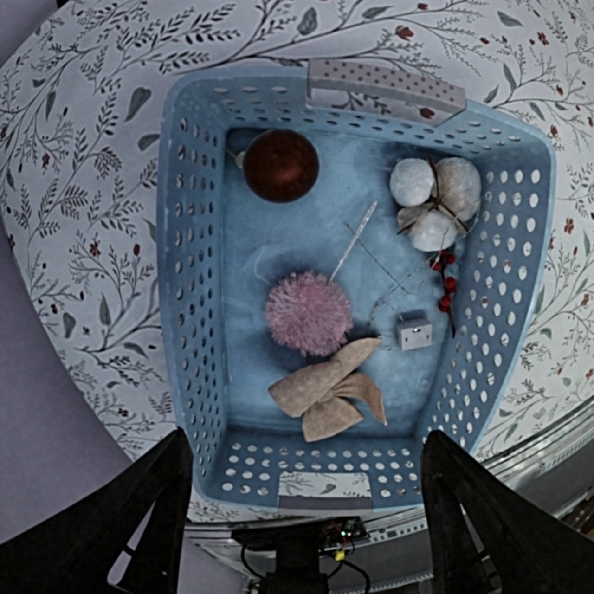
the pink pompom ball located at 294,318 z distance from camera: 18.4 cm
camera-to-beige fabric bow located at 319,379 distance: 19.2 cm
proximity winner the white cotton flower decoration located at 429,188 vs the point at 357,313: the white cotton flower decoration located at 429,188
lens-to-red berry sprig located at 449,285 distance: 19.4 cm
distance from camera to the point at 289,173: 15.0 cm
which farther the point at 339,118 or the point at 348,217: the point at 348,217
